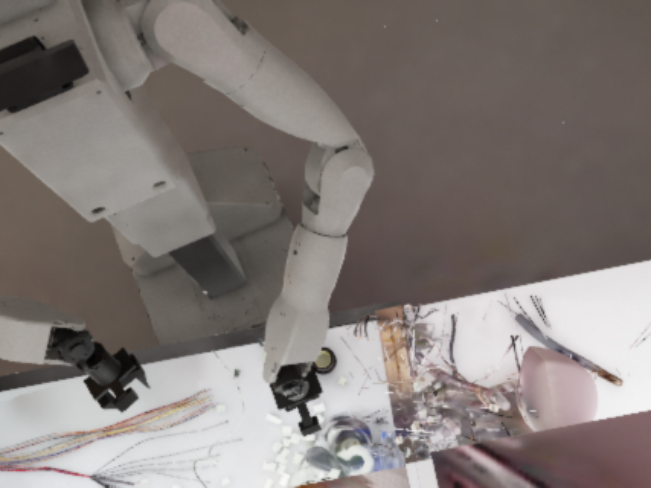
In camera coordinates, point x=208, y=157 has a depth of 2.55 m.
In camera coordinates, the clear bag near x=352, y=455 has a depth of 1.88 m.
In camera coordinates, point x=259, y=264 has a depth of 2.65 m.
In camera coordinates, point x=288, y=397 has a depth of 1.81 m.
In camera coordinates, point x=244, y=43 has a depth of 1.40 m.
